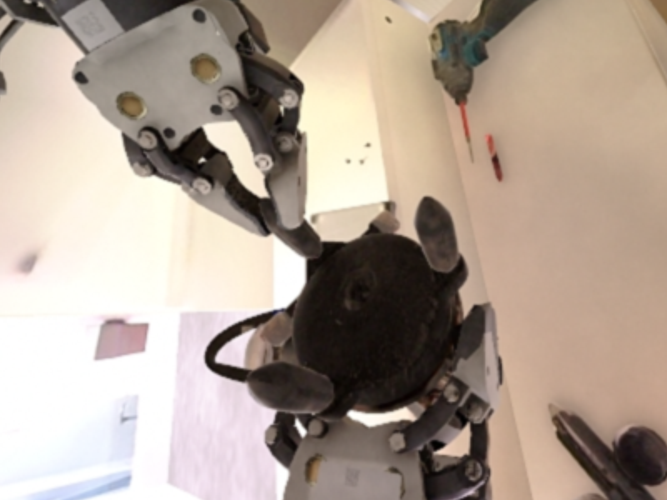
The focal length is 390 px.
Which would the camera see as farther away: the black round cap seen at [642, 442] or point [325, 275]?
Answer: From the camera's viewpoint, the farther of the black round cap seen at [642, 442] and point [325, 275] is the black round cap seen at [642, 442].
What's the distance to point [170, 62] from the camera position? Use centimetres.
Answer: Seen from the camera, point [170, 62] lies at a depth of 17.0 centimeters.
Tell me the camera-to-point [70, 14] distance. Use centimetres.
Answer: The camera is separated from point [70, 14] by 15.3 centimeters.
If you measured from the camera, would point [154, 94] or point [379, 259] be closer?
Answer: In this photo, of point [154, 94] and point [379, 259], the one closer to the camera is point [154, 94].
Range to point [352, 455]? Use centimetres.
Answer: From the lens, point [352, 455] is about 20.7 centimeters away.
